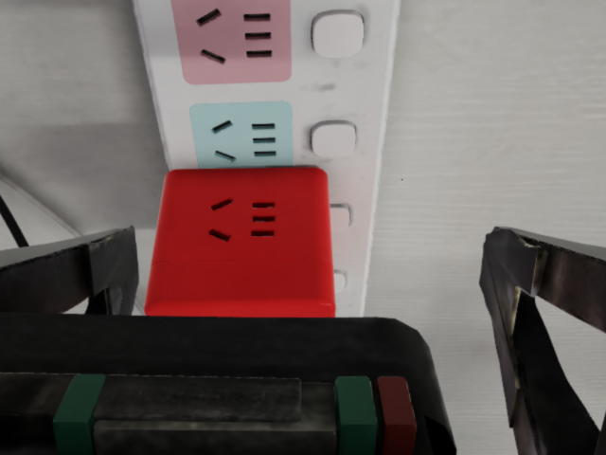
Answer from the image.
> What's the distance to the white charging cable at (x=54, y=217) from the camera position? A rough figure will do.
30 cm, roughly.
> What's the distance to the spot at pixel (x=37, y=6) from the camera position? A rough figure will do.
22 cm, roughly.
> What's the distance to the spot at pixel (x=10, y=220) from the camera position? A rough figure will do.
26 cm, roughly.
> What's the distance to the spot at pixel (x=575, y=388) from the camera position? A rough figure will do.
45 cm, roughly.
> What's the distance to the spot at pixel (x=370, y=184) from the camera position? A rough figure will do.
26 cm, roughly.
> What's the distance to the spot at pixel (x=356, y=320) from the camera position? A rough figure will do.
7 cm, roughly.
